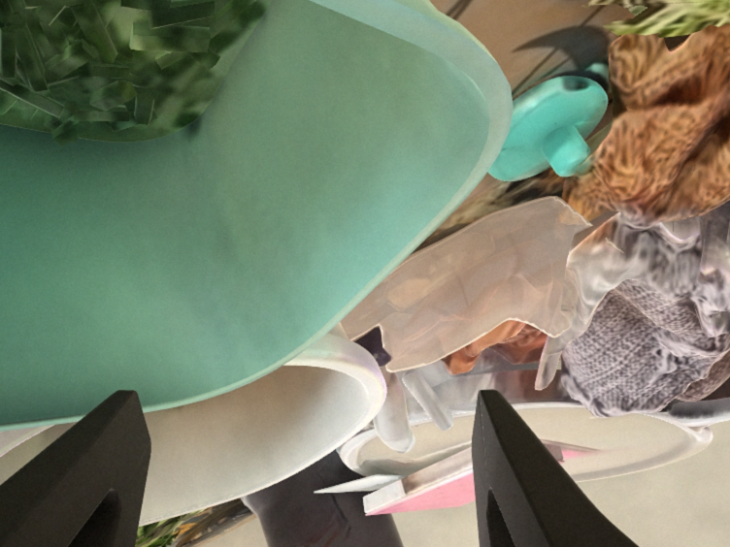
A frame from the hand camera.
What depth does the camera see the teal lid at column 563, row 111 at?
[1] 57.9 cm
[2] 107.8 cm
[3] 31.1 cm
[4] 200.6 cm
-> 3
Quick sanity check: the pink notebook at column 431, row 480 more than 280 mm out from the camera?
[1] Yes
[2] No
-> 1
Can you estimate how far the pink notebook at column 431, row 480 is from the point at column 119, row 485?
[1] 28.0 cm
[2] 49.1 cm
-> 2
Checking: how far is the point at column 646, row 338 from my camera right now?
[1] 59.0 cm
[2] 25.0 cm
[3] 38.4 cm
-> 3
